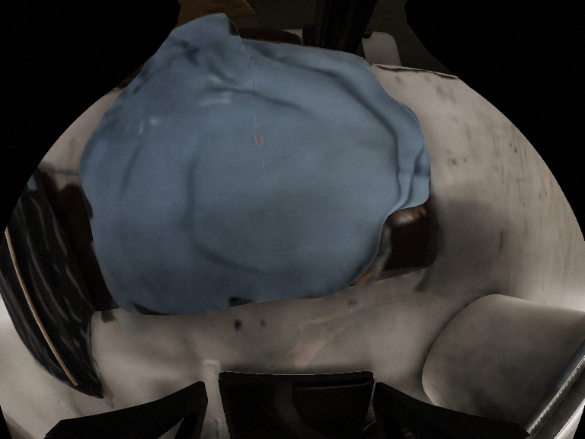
Input: Up or down in the image to point at point (494, 216)?
Output: up
Input: Would a 0.02 metres advance of the TCP along its approach vector fall short of point (302, 317)?
Output: No.
Input: to point at point (369, 364) how must the gripper move in left right and up down
(Unit: meters)
Output: 0.039 to the right, 0.012 up
Input: How far left or right should I steer the arm to line up with point (494, 216)? (Unit: meters)
Output: 0.106 to the right
Input: What's the range from the camera to point (369, 364)? (Unit: meters)
Output: 0.107
Input: Along the approach direction, how far is point (494, 216) past the fingertips? (Unit: meters)
Output: 0.006
